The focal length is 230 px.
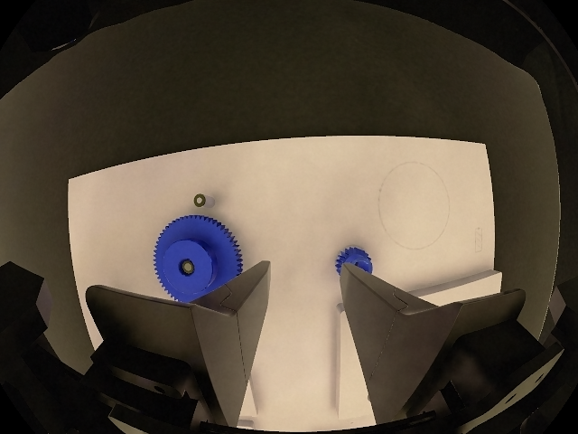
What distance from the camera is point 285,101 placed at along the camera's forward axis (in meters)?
0.152

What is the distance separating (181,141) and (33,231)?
23.7 cm

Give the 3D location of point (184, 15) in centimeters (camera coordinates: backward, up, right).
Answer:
(-15.0, 20.1, -10.4)

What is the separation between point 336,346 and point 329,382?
1.37 inches

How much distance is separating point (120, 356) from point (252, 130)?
150mm

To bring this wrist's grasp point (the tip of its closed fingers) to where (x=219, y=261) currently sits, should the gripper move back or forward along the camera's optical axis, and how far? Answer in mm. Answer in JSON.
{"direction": "forward", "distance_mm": 27}

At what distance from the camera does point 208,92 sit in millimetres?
152

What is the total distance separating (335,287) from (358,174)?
0.249ft

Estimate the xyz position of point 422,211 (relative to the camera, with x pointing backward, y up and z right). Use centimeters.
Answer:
(-14.5, 0.4, 9.5)

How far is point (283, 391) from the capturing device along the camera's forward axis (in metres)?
0.144

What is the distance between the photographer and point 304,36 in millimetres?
153

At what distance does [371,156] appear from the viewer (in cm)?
14.5

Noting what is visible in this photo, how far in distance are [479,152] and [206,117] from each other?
0.226m

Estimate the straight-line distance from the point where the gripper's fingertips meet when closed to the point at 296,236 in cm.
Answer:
4.0

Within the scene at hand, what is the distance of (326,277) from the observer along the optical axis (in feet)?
0.474

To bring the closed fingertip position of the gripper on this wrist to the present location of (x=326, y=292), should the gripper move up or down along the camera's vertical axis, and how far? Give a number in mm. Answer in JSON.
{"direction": "down", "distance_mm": 23}

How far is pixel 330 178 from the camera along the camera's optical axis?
0.475 ft

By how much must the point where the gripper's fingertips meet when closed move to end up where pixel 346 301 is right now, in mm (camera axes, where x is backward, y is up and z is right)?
(15, -10, 17)

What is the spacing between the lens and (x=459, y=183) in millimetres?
145

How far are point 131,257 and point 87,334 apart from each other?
131 mm

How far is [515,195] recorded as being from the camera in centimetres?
15.3

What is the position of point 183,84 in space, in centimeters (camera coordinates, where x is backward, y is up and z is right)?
(-15.2, 10.8, -8.6)
